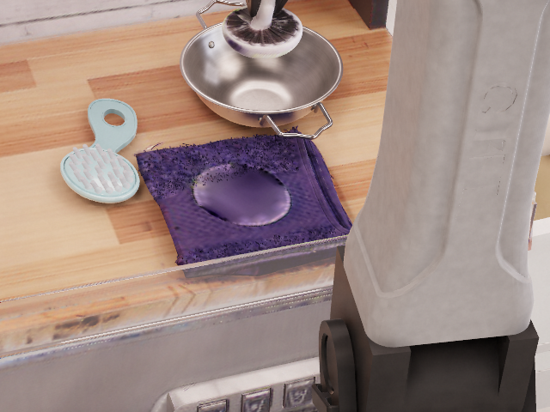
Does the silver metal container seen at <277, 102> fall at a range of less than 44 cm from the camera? No.
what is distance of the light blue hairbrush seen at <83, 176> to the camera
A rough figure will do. Its depth is about 85 cm.
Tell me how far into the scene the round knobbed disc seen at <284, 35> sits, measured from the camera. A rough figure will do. Close to 88 cm.
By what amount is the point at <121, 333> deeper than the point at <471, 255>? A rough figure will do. Roughly 25 cm farther from the camera.
